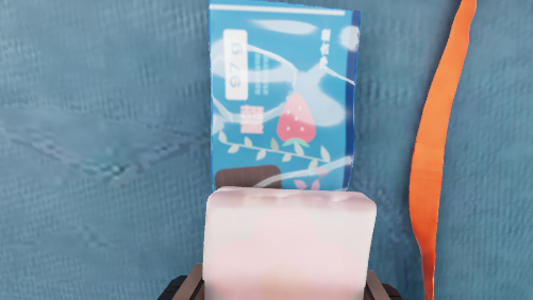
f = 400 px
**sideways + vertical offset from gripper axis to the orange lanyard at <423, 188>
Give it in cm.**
6.6 cm right and 3.3 cm up.

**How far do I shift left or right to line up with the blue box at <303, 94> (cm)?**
0.7 cm right to line up with the blue box at <303, 94>.

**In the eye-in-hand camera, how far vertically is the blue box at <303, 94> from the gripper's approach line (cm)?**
Offset is 7.5 cm up.

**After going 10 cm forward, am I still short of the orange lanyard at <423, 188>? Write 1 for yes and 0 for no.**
0

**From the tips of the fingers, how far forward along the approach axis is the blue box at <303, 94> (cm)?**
1.0 cm ahead.

